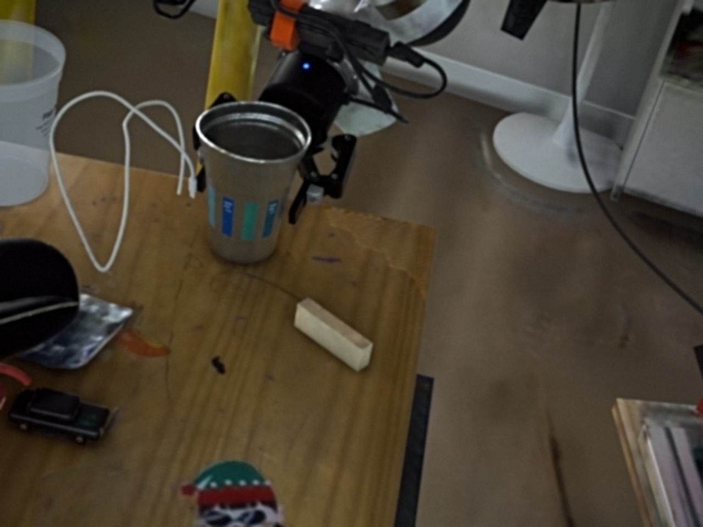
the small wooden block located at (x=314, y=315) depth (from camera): 1096 millimetres
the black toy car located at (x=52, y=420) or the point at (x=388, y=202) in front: the black toy car located at (x=52, y=420)
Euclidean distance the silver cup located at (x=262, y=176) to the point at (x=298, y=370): 169 millimetres
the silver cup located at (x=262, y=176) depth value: 1102 millimetres
